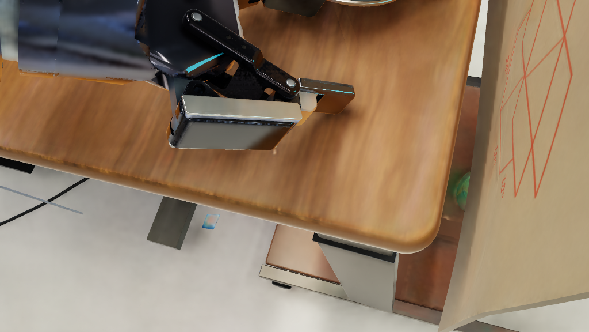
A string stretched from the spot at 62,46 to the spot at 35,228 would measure 112.2 cm.
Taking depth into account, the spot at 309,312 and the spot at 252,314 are 11.9 cm apart.
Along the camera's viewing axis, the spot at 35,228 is 117.7 cm out.
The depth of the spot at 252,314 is 100.9 cm.
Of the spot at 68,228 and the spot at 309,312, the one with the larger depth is the spot at 68,228.
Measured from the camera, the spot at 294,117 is 23.7 cm away.
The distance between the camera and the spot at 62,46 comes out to 20.8 cm.
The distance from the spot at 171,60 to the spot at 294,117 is 6.4 cm.
